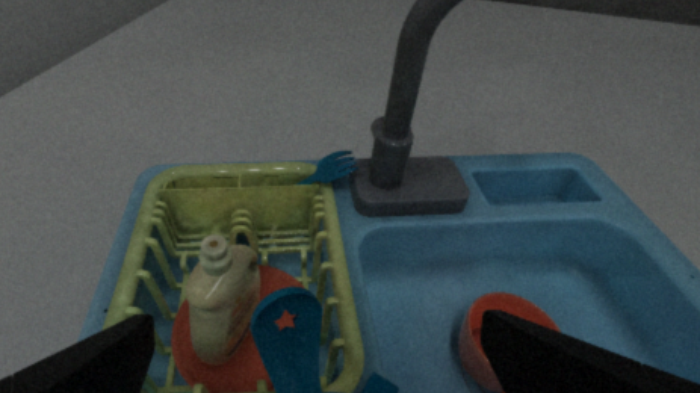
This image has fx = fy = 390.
Prompt: What is the distance that the fingertips are from the blue fork at column 327, row 173 in mm? Digits only.
Response: 198

Prompt: lateral offset of the grey toy tap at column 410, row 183 from the gripper fingers in mm? Digits only. Use signs: + is right.
Response: 82

Prompt: Would the tool's pointing direction hit within 30 mm of point column 325, row 259?
Response: no

Prompt: Determine the left-right offset of the yellow green dish basket at column 203, row 194 from the fingertips. Answer in mm. Digits only. Count right as positive.
Response: -72

